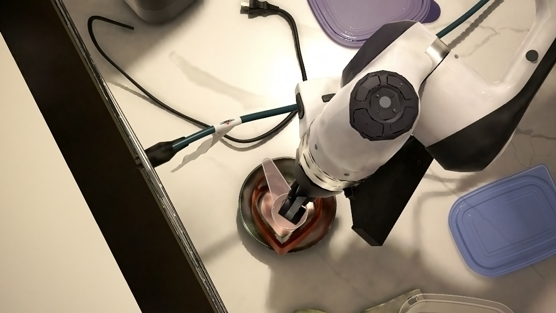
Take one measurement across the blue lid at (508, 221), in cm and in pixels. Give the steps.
Real size ≈ 12.3 cm
Opposite edges: (493, 181), (525, 266)
Size in the image = sqrt((525 - 493)^2 + (266 - 181)^2) = 91 px
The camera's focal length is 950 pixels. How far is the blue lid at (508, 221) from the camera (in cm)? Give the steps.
Distance from the camera = focal length * real size / size in the image = 950 * 12.3 / 91 = 128.4 cm
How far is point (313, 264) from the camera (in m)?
1.285
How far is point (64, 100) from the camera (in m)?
2.327
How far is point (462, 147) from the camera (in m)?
0.980
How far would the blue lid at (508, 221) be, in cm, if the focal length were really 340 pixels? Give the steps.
Distance from the camera = focal length * real size / size in the image = 340 * 12.3 / 91 = 46.0 cm
